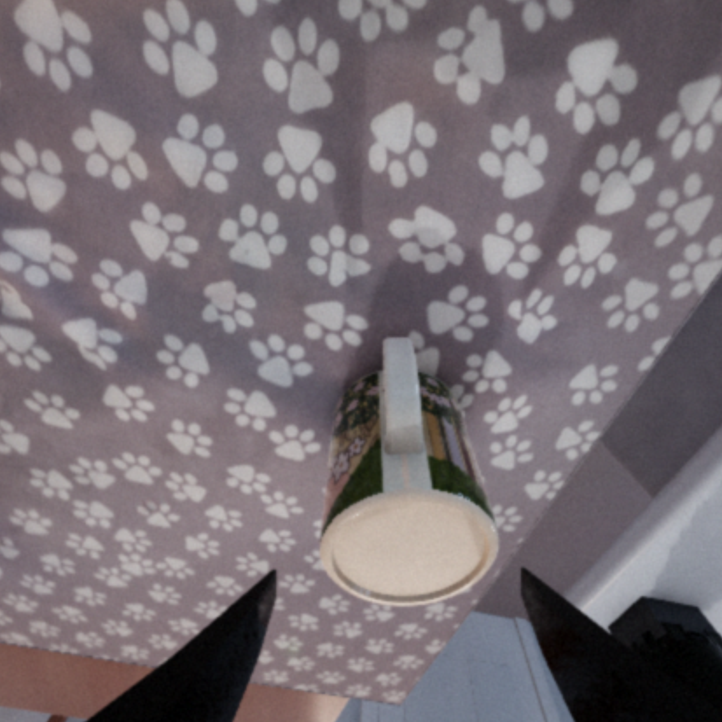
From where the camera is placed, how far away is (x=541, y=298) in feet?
0.488

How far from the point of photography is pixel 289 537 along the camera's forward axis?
0.258 m

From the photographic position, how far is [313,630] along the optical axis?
12.80 inches

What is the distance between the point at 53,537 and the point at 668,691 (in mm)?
399

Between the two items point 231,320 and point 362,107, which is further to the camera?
point 231,320

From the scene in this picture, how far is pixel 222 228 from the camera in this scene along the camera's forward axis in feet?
0.500

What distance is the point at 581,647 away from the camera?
0.253 ft

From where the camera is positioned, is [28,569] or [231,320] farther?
[28,569]

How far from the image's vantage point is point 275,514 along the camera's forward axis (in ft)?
0.803

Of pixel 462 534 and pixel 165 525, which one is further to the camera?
pixel 165 525

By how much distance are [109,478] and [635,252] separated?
37.7 cm

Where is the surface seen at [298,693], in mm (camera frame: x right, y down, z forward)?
(-70, 400, 403)

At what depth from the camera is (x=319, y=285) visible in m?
0.160

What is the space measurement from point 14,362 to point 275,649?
0.359m

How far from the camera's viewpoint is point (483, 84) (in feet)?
0.361

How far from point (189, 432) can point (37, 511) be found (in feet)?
0.562

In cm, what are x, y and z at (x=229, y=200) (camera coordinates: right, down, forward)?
(-6.3, -8.2, 14.5)
